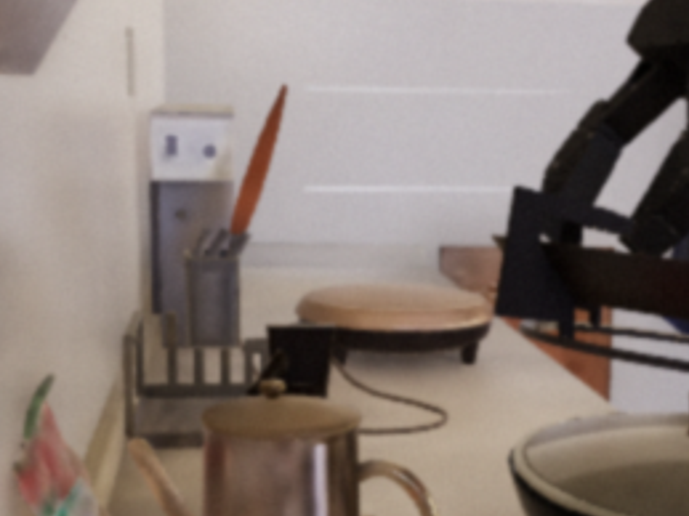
- am i right that the metal pitcher at pixel x=270, y=480 is further from camera than the gray kitchen rack at pixel x=160, y=402
(Y/N)
- N
- Taking depth into account, what's the distance between the surface at x=323, y=387 and the metal pitcher at pixel x=270, y=480?
- 163 millimeters
- Seen from the camera, which is farther off, the surface at x=570, y=261 or the surface at x=174, y=381?
- the surface at x=174, y=381
- Verify: the surface at x=349, y=291 has smaller depth from the camera than the surface at x=323, y=387. (Y/N)
- N
- Please report the distance between the lens and the surface at x=461, y=480.
- 1264 millimeters
- quick check: the surface at x=17, y=9 or the surface at x=65, y=182 closer to cam?
- the surface at x=17, y=9
- Judging from the image, how far is the surface at x=65, y=182 from the gray kitchen rack at pixel x=160, y=402?
- 554 millimeters
